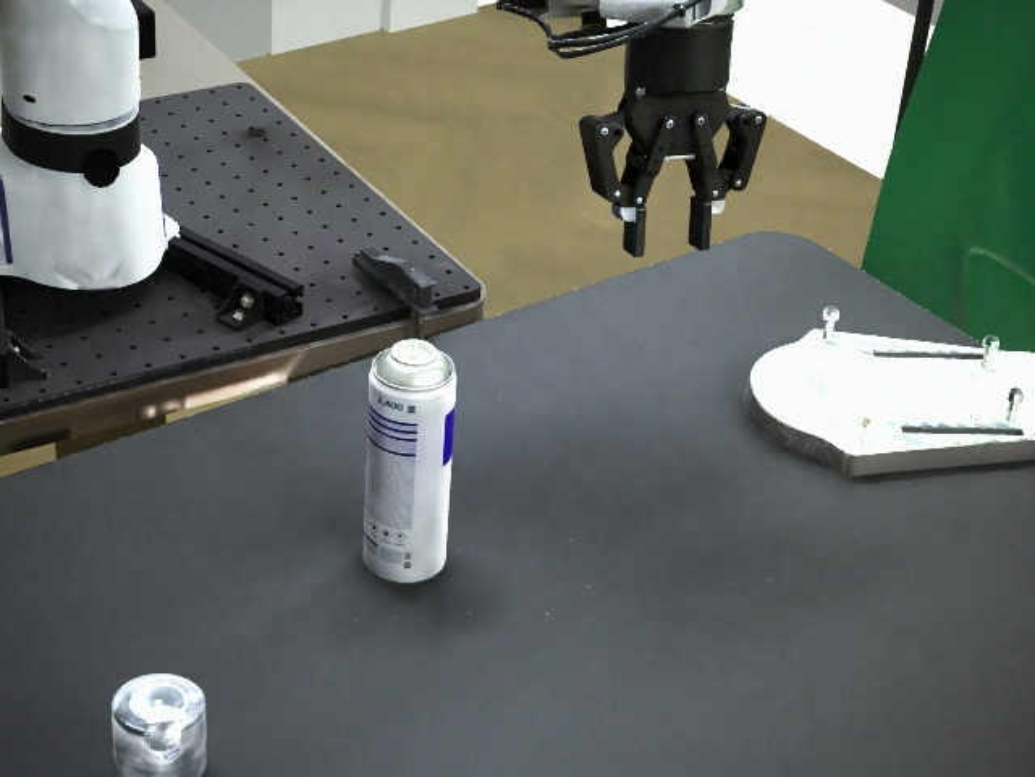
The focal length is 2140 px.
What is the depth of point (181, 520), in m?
1.589
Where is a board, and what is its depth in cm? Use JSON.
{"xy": [866, 405], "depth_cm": 174.3}
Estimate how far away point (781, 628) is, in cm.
152.9
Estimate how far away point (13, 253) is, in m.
1.759
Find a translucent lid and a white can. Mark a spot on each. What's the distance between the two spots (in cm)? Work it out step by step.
Translucent lid: pixel (159, 722), depth ≈ 133.1 cm
White can: pixel (405, 552), depth ≈ 152.5 cm
Gap across the image ≈ 16.9 cm
Depth gap = 152.5 - 133.1 = 19.4 cm
Total distance = sqrt(gap across the image^2 + depth gap^2) = sqrt(16.9^2 + 19.4^2) = 25.7 cm
